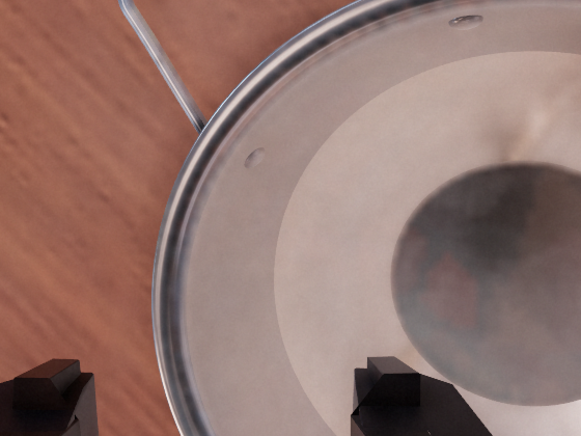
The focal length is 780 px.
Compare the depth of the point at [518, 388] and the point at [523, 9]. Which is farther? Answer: the point at [518, 388]
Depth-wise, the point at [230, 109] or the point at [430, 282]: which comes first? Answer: the point at [230, 109]
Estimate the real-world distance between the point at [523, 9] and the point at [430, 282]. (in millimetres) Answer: 51 millimetres
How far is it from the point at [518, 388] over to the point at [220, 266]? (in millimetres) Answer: 52 millimetres
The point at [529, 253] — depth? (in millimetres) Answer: 119 millimetres
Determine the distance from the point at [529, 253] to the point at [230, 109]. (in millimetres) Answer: 53 millimetres
